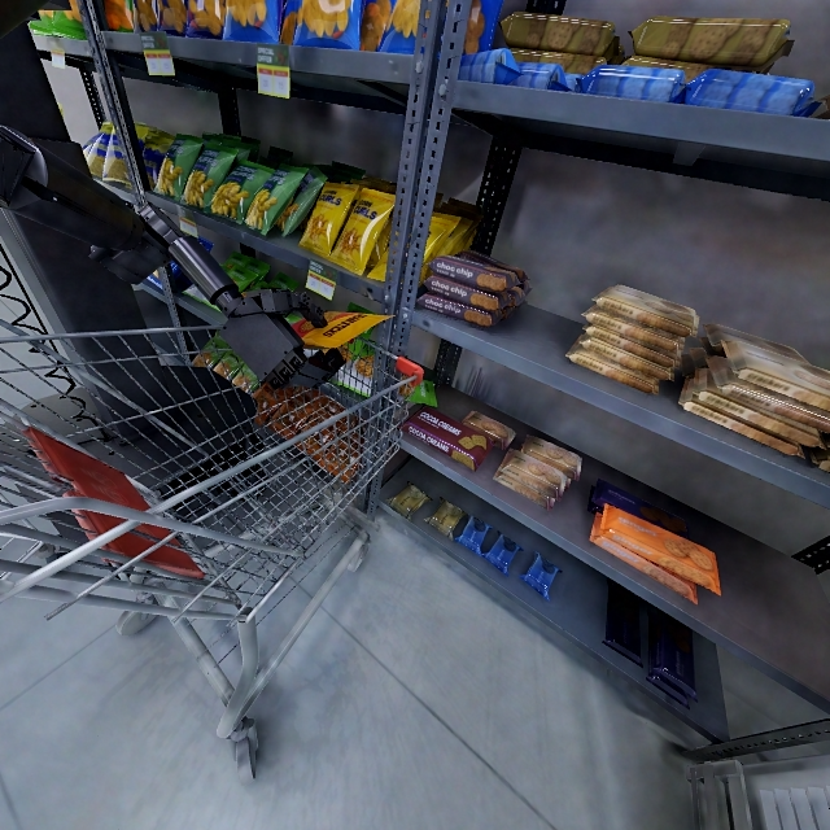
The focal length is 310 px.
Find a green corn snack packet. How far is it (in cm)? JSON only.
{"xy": [282, 192], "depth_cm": 88.9}
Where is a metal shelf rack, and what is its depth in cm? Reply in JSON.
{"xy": [449, 53], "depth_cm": 49.0}
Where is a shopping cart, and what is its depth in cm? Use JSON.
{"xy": [129, 542], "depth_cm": 38.6}
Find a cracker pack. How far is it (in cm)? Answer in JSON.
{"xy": [640, 310], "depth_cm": 55.8}
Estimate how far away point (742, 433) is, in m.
0.527
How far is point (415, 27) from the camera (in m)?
0.553
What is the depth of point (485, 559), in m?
1.055
